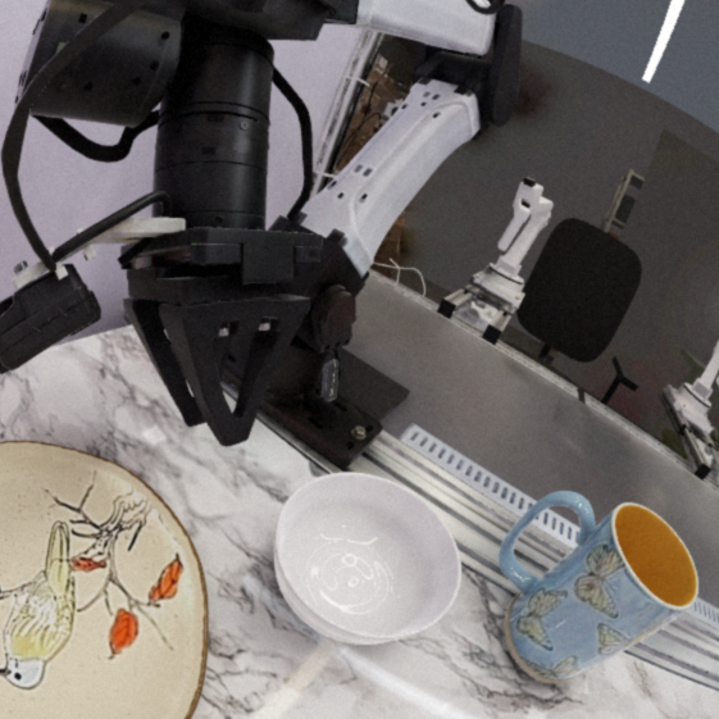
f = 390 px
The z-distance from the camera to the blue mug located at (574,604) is 17 cm.
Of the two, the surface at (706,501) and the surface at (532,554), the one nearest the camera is the surface at (532,554).
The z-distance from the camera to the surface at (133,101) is 11 cm.
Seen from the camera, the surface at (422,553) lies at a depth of 23 cm.
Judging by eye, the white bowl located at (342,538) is 24 cm from the camera.
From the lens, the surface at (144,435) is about 26 cm away.
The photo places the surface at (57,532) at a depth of 16 cm.
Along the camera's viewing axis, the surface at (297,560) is 22 cm out.
